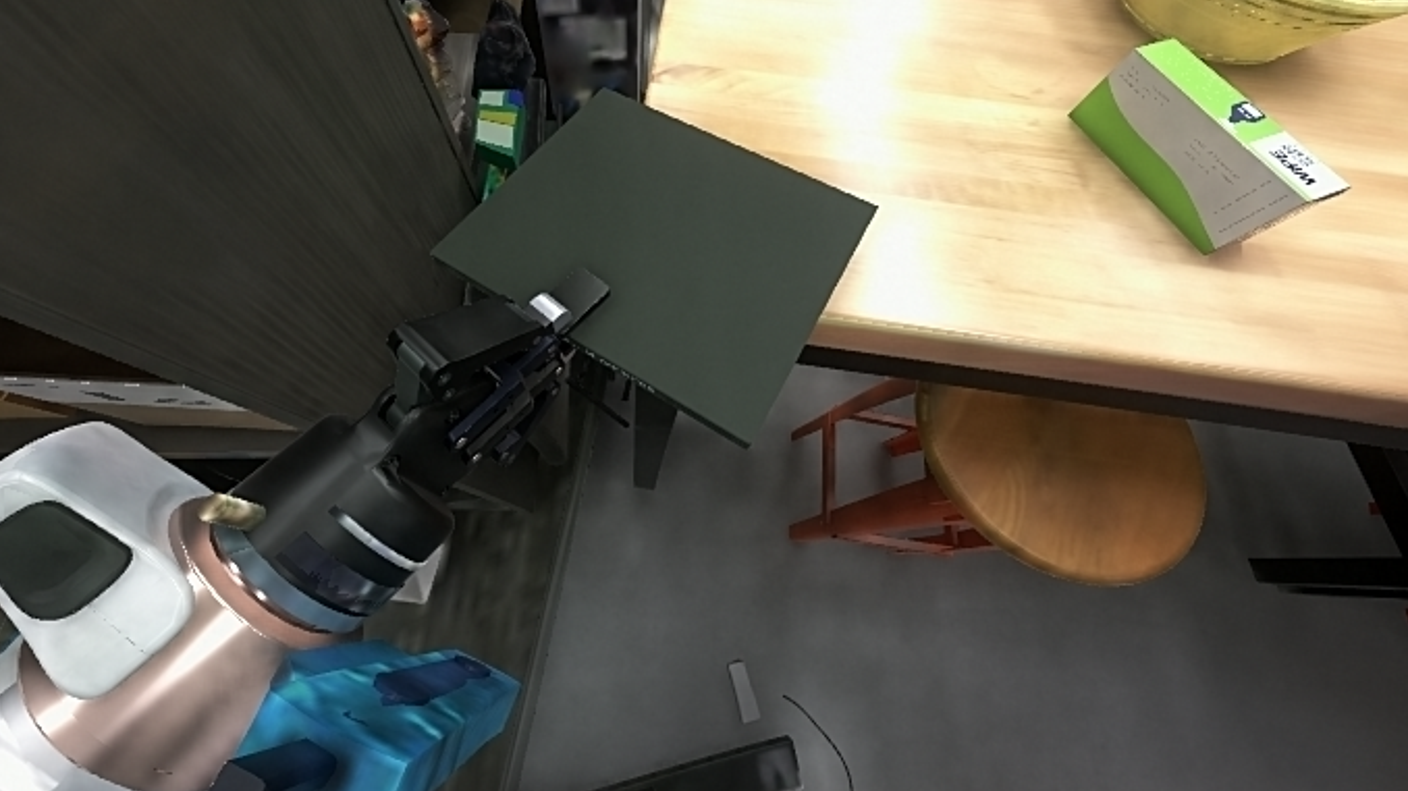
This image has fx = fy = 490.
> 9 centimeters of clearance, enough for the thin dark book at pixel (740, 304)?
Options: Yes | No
No
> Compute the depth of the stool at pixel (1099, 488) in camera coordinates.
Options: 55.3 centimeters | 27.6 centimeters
55.3 centimeters
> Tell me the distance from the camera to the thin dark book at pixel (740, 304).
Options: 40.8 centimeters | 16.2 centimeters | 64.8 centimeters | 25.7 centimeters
25.7 centimeters
